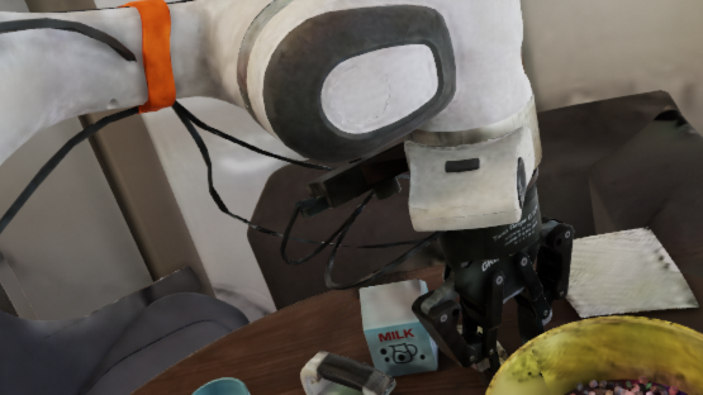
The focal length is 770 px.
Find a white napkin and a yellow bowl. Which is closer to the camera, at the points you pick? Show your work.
White napkin: at (627, 277), depth ≈ 67.7 cm
Yellow bowl: at (568, 344), depth ≈ 54.3 cm
Compare the depths: 54.3 < 67.7
Answer: yellow bowl
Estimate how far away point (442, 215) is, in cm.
44.0
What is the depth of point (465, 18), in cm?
43.6
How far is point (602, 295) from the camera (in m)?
0.662
